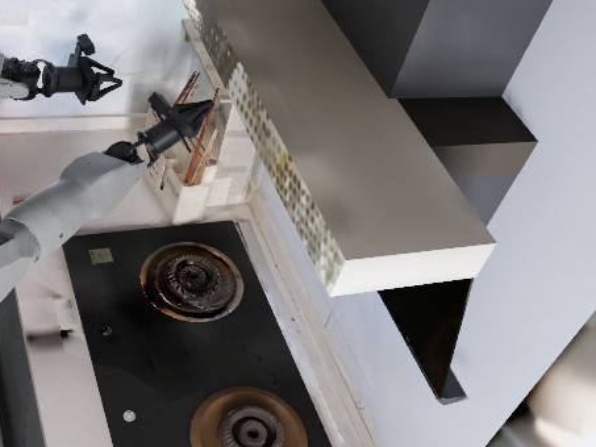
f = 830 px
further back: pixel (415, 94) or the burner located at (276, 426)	burner located at (276, 426)
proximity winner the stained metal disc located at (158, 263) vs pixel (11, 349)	stained metal disc located at (158, 263)
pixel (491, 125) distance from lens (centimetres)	114
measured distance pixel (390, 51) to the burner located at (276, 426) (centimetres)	78
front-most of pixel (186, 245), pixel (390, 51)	pixel (390, 51)
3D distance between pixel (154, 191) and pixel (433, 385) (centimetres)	95
